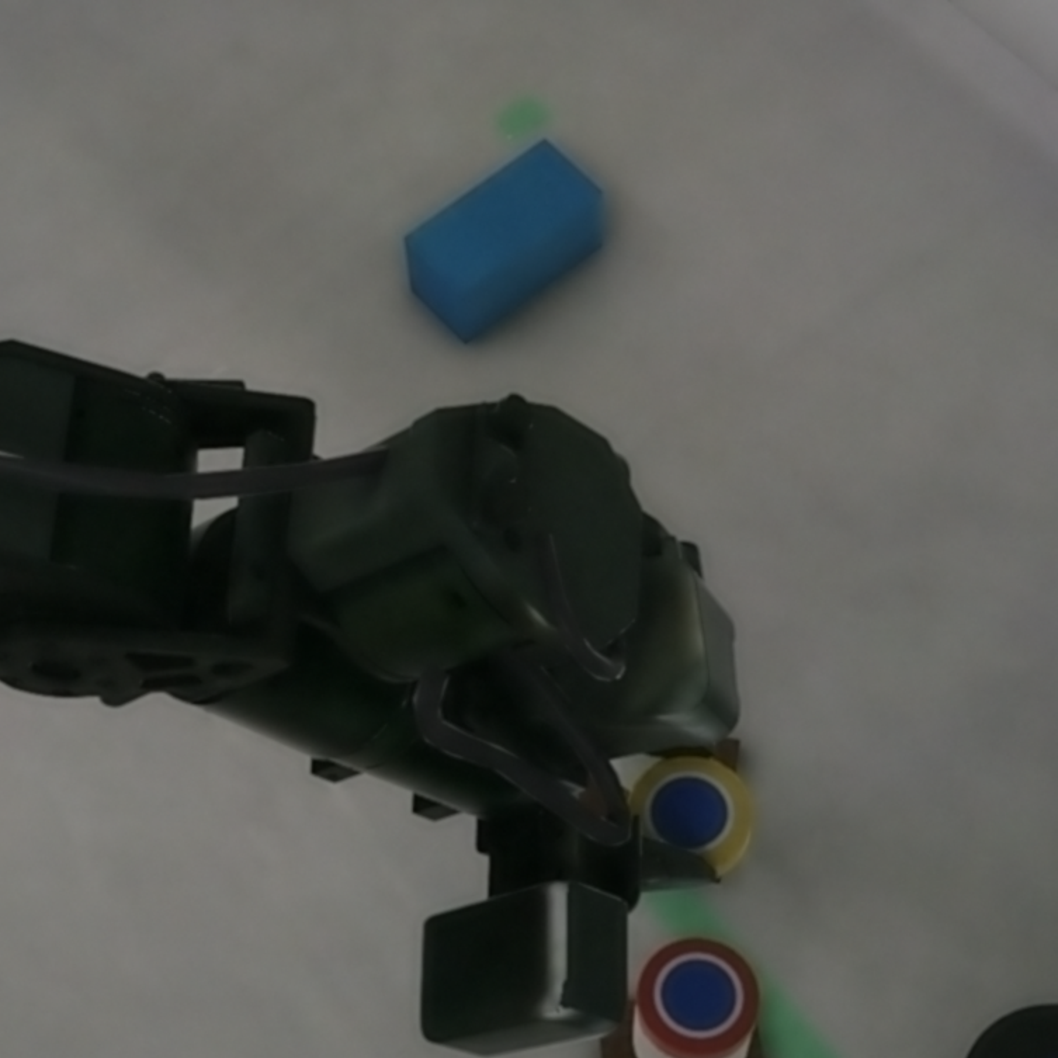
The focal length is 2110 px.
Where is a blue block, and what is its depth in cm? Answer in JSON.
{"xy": [481, 262], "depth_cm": 90.9}
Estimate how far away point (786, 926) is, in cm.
81.7
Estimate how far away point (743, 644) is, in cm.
86.7
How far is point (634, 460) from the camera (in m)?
0.91
